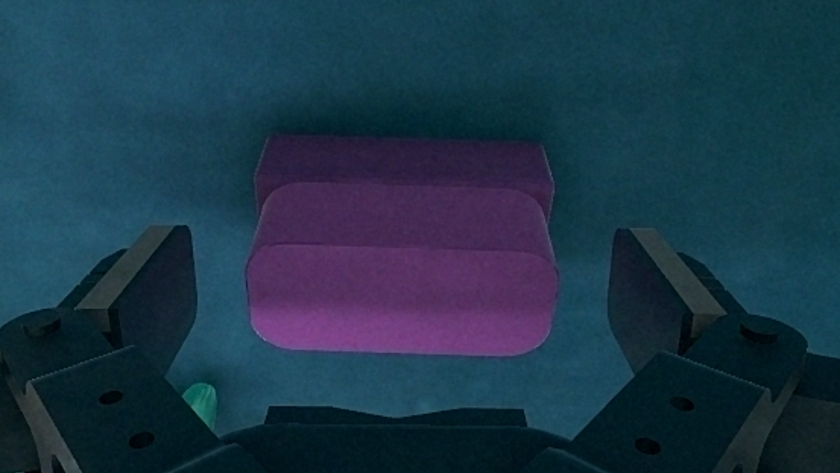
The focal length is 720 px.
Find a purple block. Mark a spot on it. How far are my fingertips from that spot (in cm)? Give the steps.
Where the fingertips would meet: at (401, 257), depth ≈ 15.3 cm
Purple block: at (389, 263), depth ≈ 13.9 cm
Forward = object depth - fingertip depth = 13.9 - 15.3 = -1.4 cm
Right of the fingertips ≈ -0.2 cm
Down from the fingertips ≈ 0.0 cm
Straight-line distance = sqrt(forward^2 + right^2 + down^2) = sqrt((-1.4)^2 + (-0.2)^2 + 0.0^2) = 1.4 cm
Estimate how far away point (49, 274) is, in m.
0.193
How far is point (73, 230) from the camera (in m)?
0.185
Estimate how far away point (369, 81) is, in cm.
16.1
